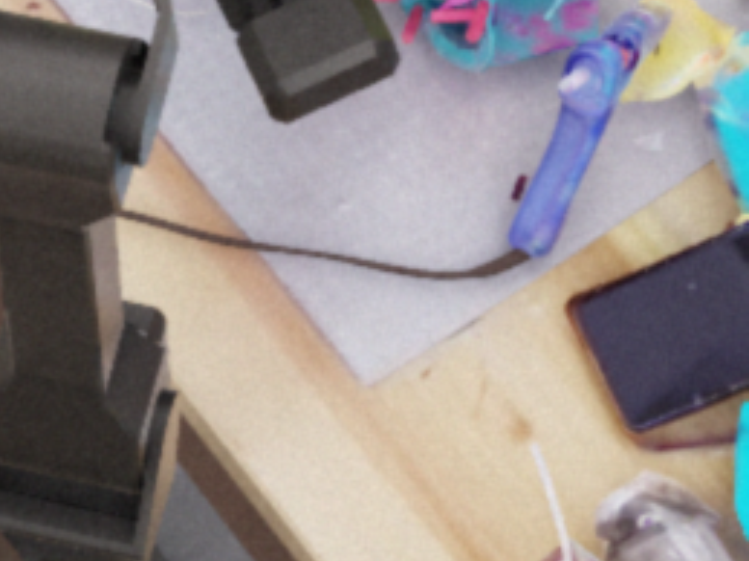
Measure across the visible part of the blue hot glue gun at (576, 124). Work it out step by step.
Actual size ≈ 12.6 cm
Opposite edges: (511, 246), (641, 3)
Size in pixels = √((641 − 511)² + (246 − 3)²) = 276 px
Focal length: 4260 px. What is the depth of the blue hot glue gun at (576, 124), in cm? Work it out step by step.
Distance from the camera = focal length × actual size / size in pixels = 4260 × 12.6 / 276 = 194.5 cm
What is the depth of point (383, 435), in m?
1.903
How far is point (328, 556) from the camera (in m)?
1.875
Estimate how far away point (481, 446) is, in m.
1.898
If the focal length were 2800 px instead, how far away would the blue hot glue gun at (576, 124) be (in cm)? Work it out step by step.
Distance from the camera = focal length × actual size / size in pixels = 2800 × 12.6 / 276 = 127.8 cm
